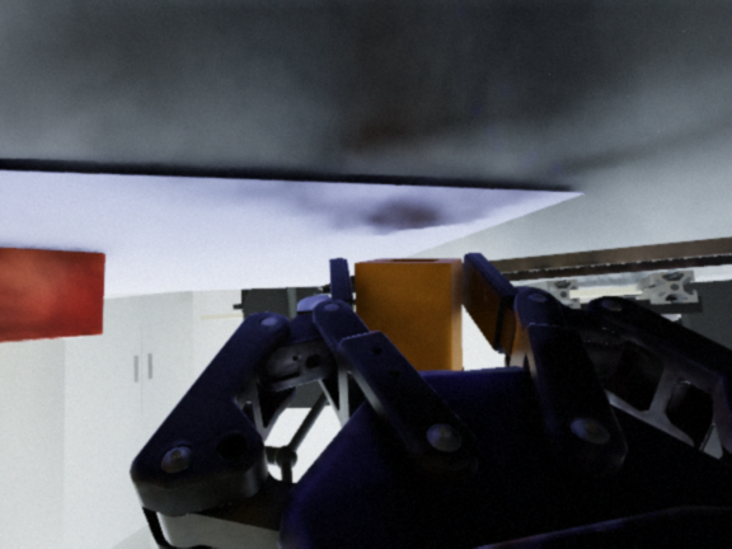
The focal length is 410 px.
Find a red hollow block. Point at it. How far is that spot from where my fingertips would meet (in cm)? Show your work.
Where the fingertips would meet: pixel (403, 275), depth ≈ 17.0 cm
Red hollow block: pixel (45, 295), depth ≈ 16.2 cm
Ahead = object depth - fingertip depth = 16.2 - 17.0 = -0.8 cm
Right of the fingertips ≈ -14.4 cm
Down from the fingertips ≈ 0.8 cm
Total distance = √(ahead² + right² + down²) = √((-0.8)² + (-14.4)² + 0.8²) = 14.4 cm
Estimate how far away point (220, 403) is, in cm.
8.7
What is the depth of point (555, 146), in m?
0.10
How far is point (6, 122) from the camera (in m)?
0.07
